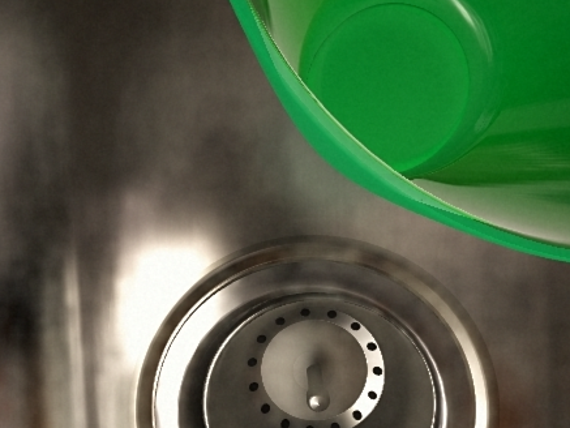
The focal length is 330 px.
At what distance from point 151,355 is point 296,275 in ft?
0.18

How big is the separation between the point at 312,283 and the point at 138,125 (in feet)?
0.24

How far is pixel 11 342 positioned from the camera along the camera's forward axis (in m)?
0.10

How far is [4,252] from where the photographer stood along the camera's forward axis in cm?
9.7

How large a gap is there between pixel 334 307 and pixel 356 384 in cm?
3.7

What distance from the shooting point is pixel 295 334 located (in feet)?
0.44

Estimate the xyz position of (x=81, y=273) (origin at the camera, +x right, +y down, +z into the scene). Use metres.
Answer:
(-0.067, 0.021, 0.104)

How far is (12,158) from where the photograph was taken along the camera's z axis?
0.326 ft

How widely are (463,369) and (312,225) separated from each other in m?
0.07

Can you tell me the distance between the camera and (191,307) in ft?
0.35

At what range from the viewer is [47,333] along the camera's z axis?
0.10m

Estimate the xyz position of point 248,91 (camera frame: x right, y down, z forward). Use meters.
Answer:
(-0.012, -0.036, 0.105)

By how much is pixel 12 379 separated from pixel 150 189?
7.4cm

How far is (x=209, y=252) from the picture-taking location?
0.347 feet

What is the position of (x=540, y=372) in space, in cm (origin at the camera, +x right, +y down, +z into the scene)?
(8.4, 5.4, 10.6)

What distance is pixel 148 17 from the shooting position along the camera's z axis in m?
0.10

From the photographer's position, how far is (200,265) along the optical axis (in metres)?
0.11
